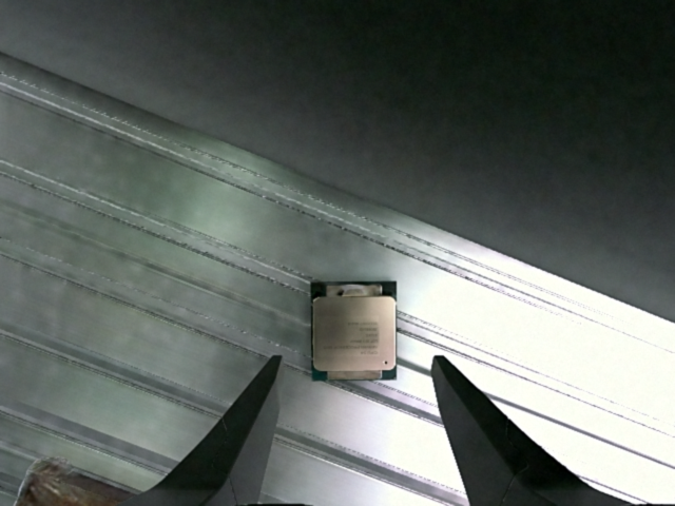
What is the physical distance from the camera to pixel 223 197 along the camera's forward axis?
0.158m

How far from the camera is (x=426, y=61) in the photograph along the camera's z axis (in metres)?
0.039

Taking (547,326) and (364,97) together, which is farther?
(547,326)

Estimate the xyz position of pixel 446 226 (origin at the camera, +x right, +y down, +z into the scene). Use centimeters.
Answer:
(5.1, -1.3, 14.3)

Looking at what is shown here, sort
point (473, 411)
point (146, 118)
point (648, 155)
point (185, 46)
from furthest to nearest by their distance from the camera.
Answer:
point (146, 118), point (473, 411), point (185, 46), point (648, 155)

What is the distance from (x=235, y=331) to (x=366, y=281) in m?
0.080

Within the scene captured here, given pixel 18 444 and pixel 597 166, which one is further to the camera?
pixel 18 444

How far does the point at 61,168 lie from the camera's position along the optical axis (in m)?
0.157

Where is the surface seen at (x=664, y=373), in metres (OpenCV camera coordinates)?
(0.177, 0.065, 0.164)

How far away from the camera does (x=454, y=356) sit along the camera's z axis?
0.163 meters

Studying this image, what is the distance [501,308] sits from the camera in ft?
0.532

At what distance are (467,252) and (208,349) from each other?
146 mm

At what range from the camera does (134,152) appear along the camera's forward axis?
0.515 feet

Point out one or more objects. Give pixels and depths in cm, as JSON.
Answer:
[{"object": "cpu", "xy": [342, 353], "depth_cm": 15.6}]

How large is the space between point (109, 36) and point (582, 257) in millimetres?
152

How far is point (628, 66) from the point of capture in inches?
1.14

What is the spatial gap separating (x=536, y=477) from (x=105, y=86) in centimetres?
20.9

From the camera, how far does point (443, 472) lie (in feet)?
0.543
